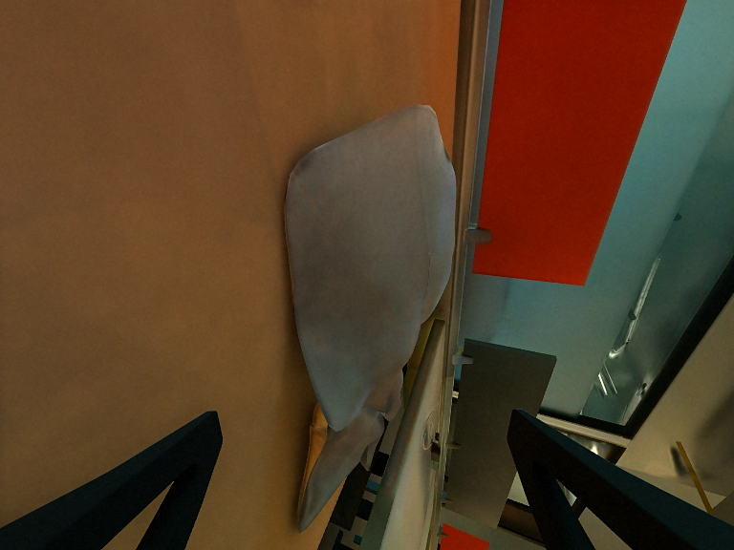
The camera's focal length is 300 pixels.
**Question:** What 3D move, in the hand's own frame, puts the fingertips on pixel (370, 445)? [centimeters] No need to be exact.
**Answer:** Right: 1cm, then down: 19cm, then forward: 15cm

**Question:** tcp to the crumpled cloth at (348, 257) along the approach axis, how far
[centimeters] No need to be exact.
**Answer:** Approx. 11cm

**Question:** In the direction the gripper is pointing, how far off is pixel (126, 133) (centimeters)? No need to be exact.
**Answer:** Approx. 3cm

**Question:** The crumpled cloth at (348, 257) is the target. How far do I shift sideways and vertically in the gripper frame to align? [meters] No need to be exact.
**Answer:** Left: 0.01m, then up: 0.03m

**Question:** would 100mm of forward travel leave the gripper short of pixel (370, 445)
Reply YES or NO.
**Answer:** YES

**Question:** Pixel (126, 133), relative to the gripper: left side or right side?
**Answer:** Left

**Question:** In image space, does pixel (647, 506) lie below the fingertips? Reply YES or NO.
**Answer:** YES

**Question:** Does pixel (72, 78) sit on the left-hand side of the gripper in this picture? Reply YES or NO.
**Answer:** YES

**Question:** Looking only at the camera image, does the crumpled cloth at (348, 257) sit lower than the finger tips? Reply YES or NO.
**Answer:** NO

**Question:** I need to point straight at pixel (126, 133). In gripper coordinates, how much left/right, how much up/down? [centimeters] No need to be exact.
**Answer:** Left: 8cm, then up: 9cm

